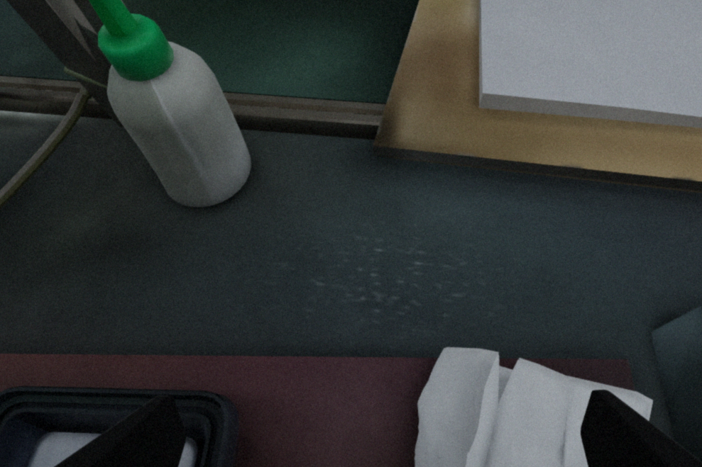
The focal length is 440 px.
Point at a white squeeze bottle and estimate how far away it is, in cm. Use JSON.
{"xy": [176, 122], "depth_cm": 22.9}
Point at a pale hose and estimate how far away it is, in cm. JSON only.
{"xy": [25, 171], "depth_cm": 27.8}
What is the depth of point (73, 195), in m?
0.301
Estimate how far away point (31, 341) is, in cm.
25.8
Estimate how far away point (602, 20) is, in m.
0.335
